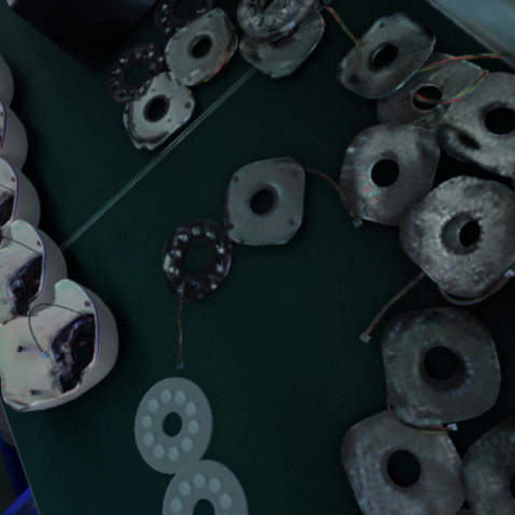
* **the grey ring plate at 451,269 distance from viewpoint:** 27.2 cm
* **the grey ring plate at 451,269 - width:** 5.7 cm
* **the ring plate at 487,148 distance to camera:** 28.3 cm
